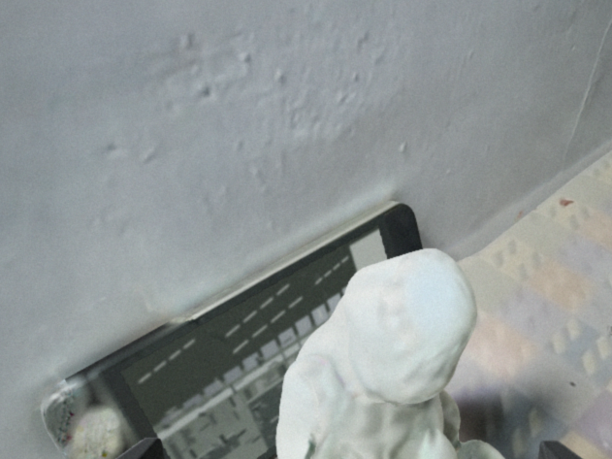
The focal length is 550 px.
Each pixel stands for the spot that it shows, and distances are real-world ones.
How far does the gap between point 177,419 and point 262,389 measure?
33 mm

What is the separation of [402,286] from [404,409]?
0.086ft

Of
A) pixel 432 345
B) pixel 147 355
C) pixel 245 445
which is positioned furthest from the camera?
pixel 245 445

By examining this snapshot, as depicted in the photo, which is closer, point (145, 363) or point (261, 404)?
point (145, 363)

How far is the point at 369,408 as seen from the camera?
0.096m

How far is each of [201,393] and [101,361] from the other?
1.42 inches

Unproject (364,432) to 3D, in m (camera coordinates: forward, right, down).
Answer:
(0.096, 0.010, 0.035)

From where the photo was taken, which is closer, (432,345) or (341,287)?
(432,345)

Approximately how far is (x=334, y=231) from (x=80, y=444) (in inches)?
4.56

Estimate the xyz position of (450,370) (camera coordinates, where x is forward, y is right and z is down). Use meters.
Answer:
(0.090, 0.024, 0.023)

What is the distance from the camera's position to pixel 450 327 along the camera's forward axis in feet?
0.277

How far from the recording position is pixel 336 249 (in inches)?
8.57

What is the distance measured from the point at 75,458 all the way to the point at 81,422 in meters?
0.012

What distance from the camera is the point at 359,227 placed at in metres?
0.222

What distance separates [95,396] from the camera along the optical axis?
6.95 inches

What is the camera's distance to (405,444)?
0.103 m

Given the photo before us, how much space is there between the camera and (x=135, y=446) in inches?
3.83

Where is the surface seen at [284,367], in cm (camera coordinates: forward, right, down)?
(21.4, -0.8, 5.3)

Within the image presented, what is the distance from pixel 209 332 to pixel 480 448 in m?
0.096

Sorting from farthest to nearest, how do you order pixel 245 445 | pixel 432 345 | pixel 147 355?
pixel 245 445, pixel 147 355, pixel 432 345

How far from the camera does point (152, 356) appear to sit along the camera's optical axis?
0.184 m

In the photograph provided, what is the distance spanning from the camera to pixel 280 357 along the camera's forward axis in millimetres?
212

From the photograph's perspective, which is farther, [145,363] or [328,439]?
[145,363]
